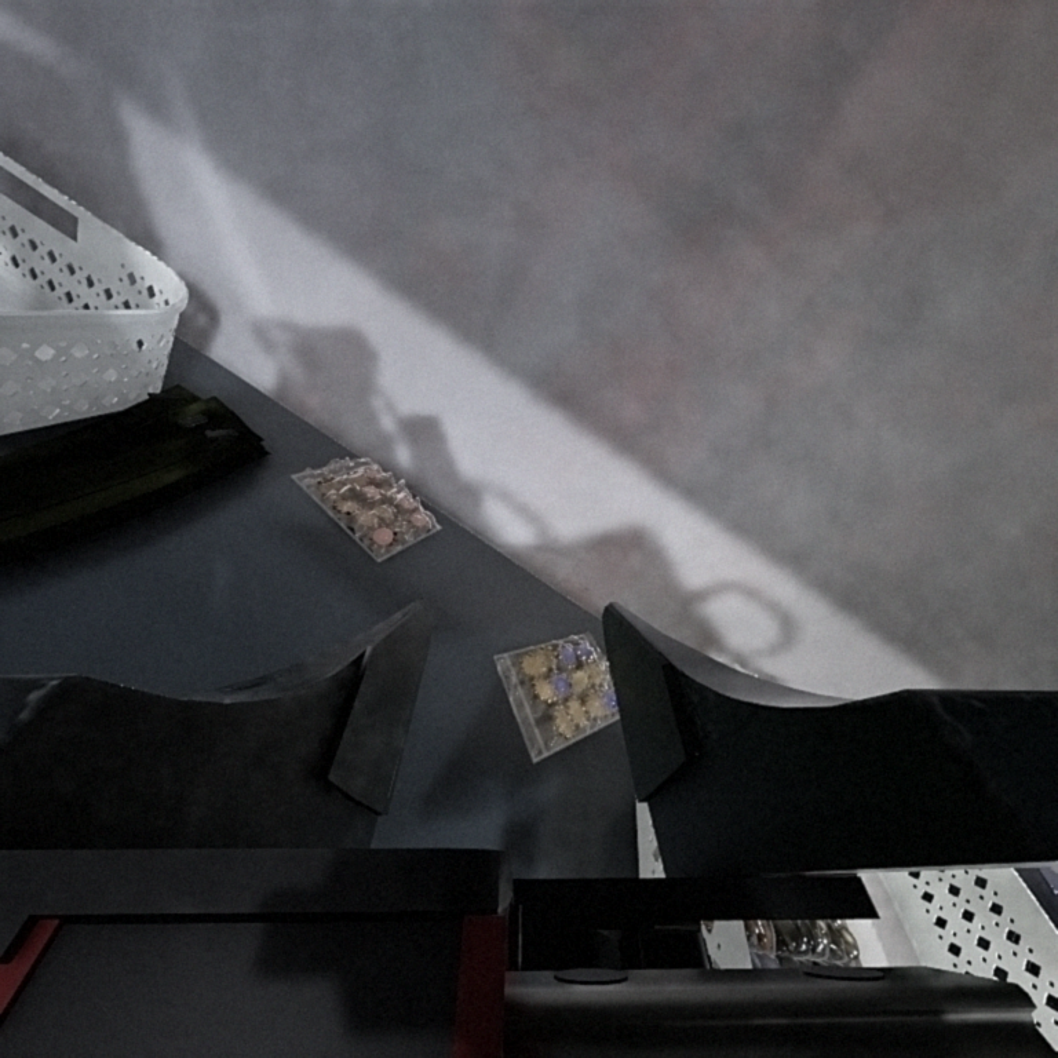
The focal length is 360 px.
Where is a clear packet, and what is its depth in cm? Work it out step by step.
Location: (396, 509)
Edge pixels: (329, 461), (413, 543)
Size in pixels = √((413 - 329)² + (543 - 461)²) = 117 px
Actual size ≈ 8.4 cm
Depth = focal length · actual size / size in pixels = 360 · 8.4 / 117 = 25.8 cm
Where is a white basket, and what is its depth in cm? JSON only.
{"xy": [94, 364], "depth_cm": 17.0}
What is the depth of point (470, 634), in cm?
22.0
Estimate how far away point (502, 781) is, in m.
0.173
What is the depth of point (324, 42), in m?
0.170
